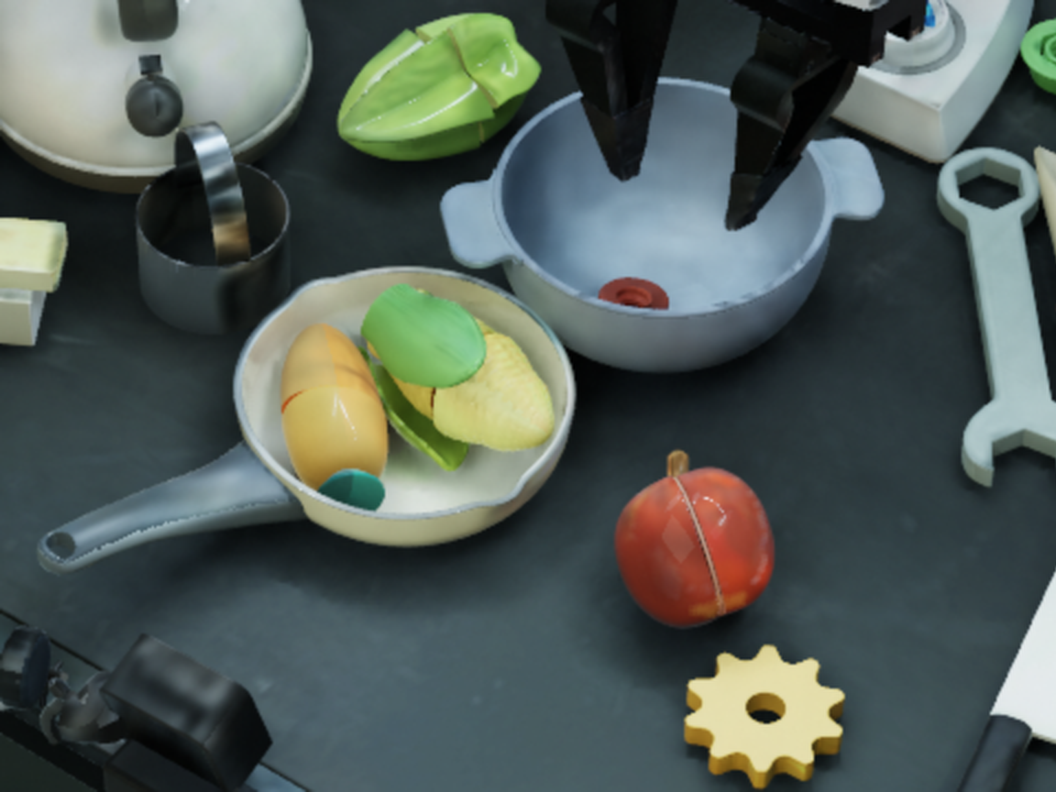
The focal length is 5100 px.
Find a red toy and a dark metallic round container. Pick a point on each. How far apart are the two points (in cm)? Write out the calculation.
Red toy: pixel (650, 542), depth ≈ 170.2 cm
Dark metallic round container: pixel (205, 170), depth ≈ 177.7 cm
Gap across the image ≈ 20.1 cm
Depth gap = 177.7 - 170.2 = 7.5 cm
Distance = sqrt(gap across the image^2 + depth gap^2) = sqrt(20.1^2 + 7.5^2) = 21.5 cm
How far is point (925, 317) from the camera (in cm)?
183.9
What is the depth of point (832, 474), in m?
1.786
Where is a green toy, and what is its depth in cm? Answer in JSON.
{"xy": [432, 355], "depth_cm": 175.4}
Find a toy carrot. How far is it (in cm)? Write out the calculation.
Pixel: (355, 460)
Edges: (286, 447), (386, 447)
Span in pixels = 386 - 286 = 100 px
True span ≈ 3.5 cm
Distance = focal length * true span / span in pixels = 5100 * 3.5 / 100 = 178.5 cm
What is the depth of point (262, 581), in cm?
174.2
